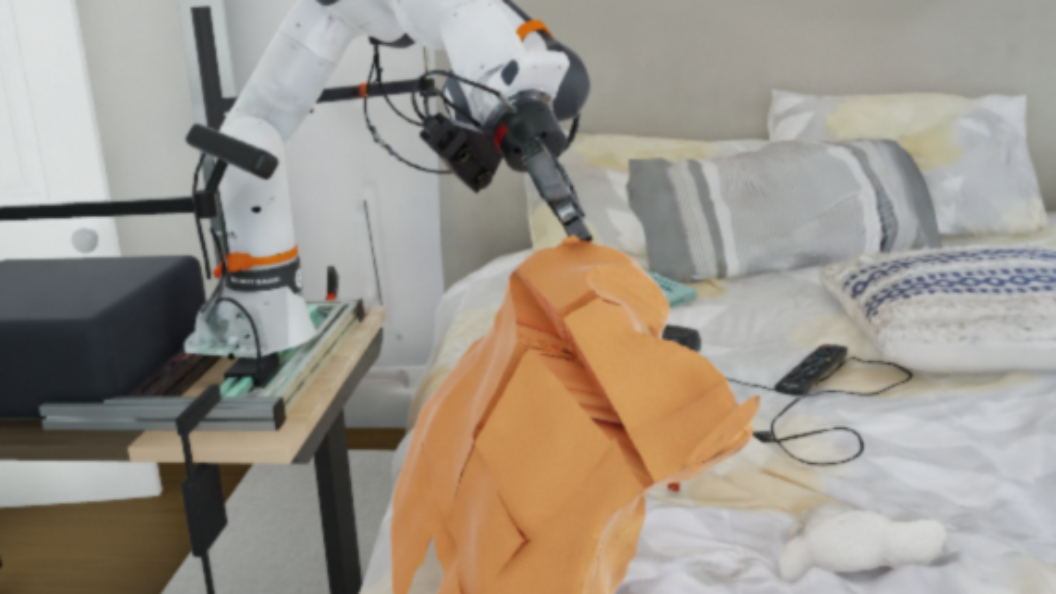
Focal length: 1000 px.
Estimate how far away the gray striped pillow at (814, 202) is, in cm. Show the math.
Actual size ≈ 67.0 cm
Edge pixels: (641, 224), (928, 188)
Apparent size = √((928 − 641)² + (224 − 188)²) = 289 px
Depth = focal length × actual size / apparent size = 1000 × 67.0 / 289 = 231.8 cm
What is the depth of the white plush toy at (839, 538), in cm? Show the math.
Actual size ≈ 17.6 cm
Edge pixels: (784, 546), (942, 525)
Apparent size = √((942 − 784)² + (546 − 525)²) = 159 px
Depth = focal length × actual size / apparent size = 1000 × 17.6 / 159 = 110.7 cm
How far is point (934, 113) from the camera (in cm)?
238.4
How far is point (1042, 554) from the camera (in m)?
1.15
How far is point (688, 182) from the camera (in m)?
2.27
